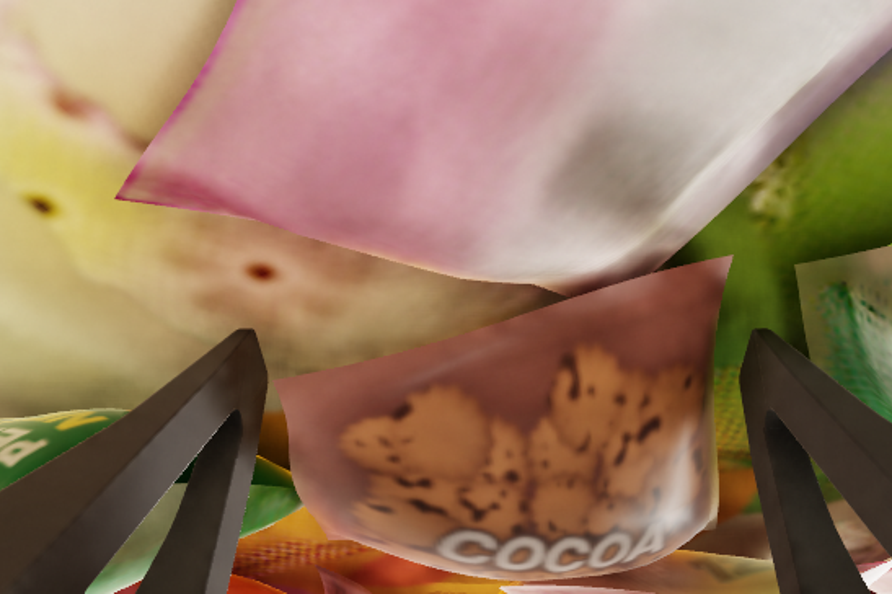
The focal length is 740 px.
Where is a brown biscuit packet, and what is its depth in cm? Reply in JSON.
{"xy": [574, 398], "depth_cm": 11.9}
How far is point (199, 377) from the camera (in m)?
0.116
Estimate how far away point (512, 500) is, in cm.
12.1
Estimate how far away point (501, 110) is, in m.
0.084
